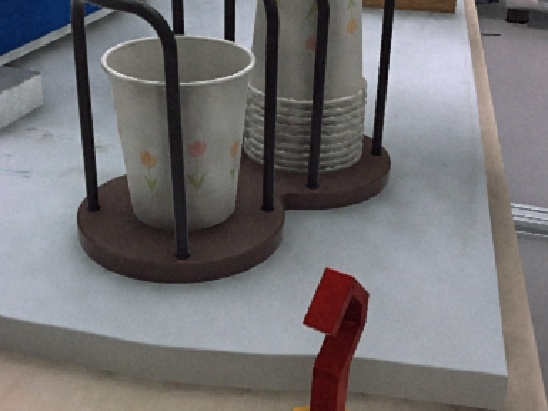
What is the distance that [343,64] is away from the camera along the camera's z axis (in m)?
0.447

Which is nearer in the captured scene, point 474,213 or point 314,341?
point 314,341

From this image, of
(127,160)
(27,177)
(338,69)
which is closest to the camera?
(127,160)

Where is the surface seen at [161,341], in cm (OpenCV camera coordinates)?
(-4.7, 5.8, 34.4)

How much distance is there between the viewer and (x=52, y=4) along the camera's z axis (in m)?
0.673

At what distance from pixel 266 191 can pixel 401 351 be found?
0.394ft

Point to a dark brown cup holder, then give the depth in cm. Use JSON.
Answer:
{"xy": [256, 204], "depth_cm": 43.3}

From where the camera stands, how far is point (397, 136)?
0.550 meters

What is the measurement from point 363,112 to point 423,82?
19.5 cm

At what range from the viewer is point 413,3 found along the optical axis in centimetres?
85.2

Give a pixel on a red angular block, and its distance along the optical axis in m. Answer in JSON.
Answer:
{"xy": [338, 293], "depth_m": 0.248}

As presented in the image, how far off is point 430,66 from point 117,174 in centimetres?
32.4

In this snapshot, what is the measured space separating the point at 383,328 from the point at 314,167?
119 millimetres

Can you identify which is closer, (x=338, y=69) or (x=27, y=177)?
(x=338, y=69)

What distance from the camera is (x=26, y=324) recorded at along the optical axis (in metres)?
0.356

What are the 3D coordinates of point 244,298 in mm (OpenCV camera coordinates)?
(-13, 43, 374)

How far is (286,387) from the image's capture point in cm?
34.7

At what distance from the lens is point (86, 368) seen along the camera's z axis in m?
0.358

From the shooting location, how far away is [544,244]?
1698 mm
